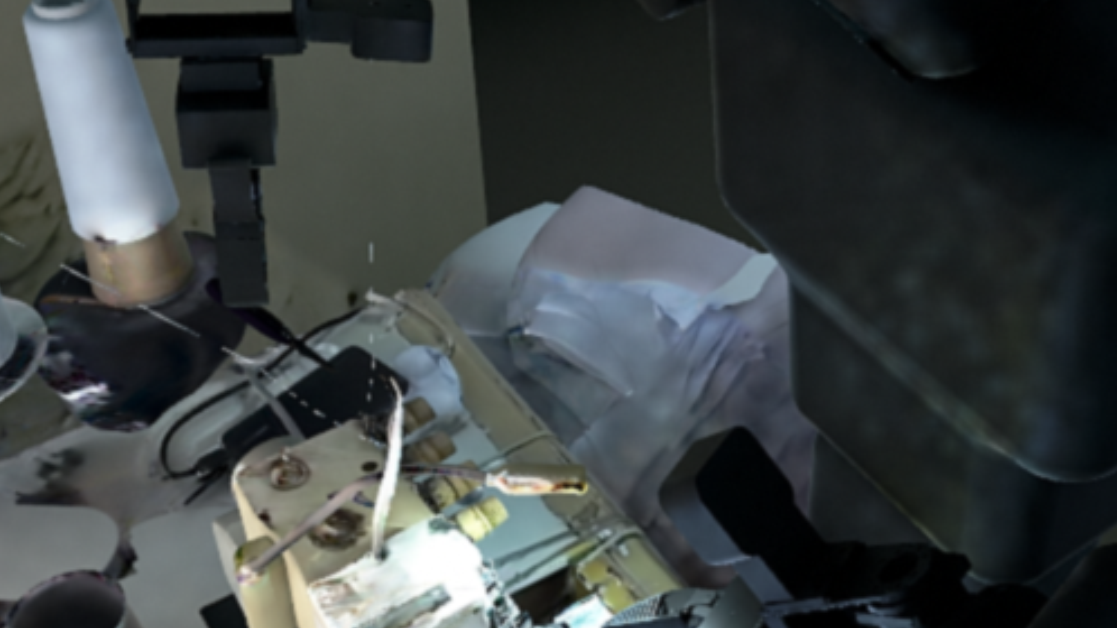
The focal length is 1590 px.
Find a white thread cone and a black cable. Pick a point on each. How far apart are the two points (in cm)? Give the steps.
White thread cone: at (72, 30), depth ~ 96.9 cm
Black cable: at (196, 467), depth ~ 115.5 cm
Gap in the image plane ~ 28.8 cm
Depth gap = 115.5 - 96.9 = 18.6 cm
Straight-line distance = sqrt(gap in the image plane**2 + depth gap**2) = sqrt(28.8**2 + 18.6**2) = 34.3 cm
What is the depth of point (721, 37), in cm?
90.4
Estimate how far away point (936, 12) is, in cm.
69.9
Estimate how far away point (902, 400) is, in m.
0.955
